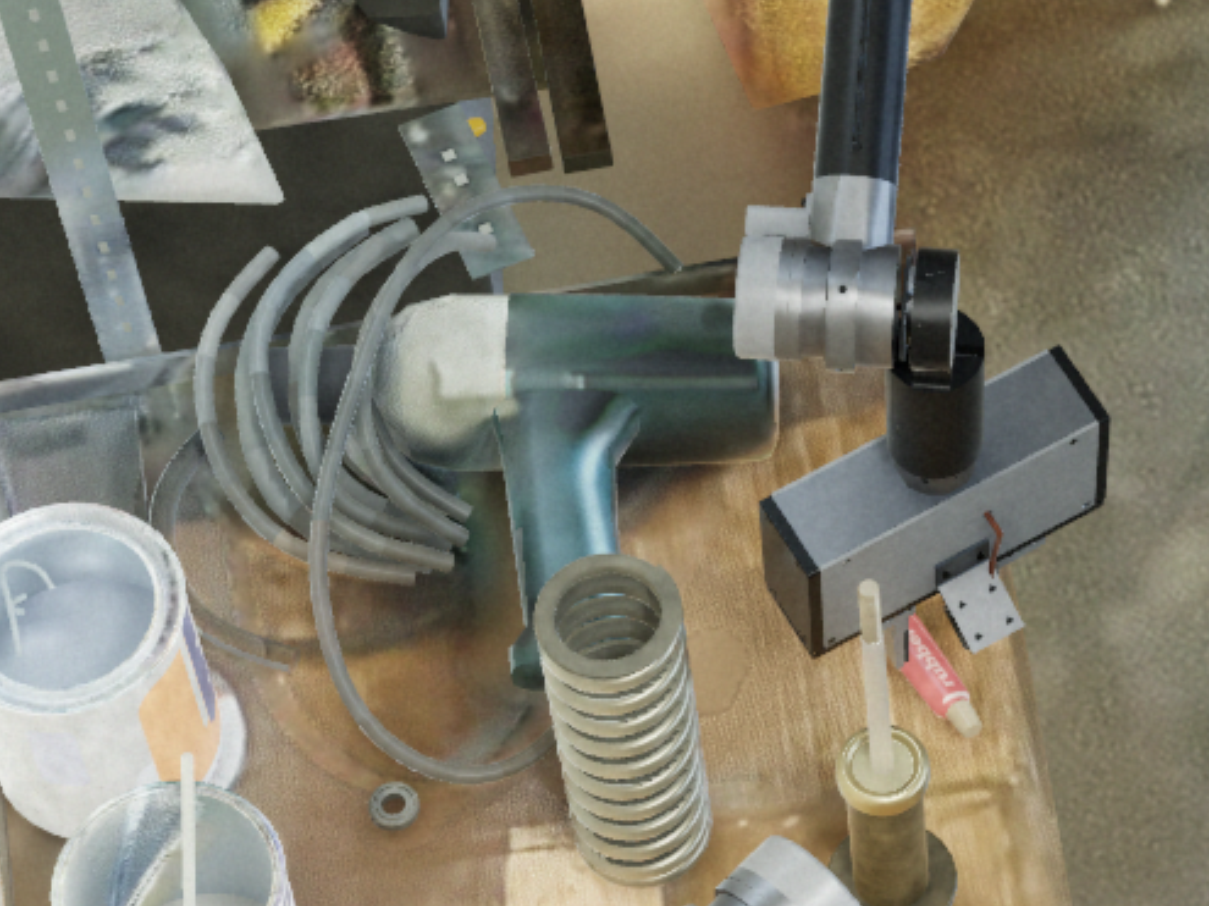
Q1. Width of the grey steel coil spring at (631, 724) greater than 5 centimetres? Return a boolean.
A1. True

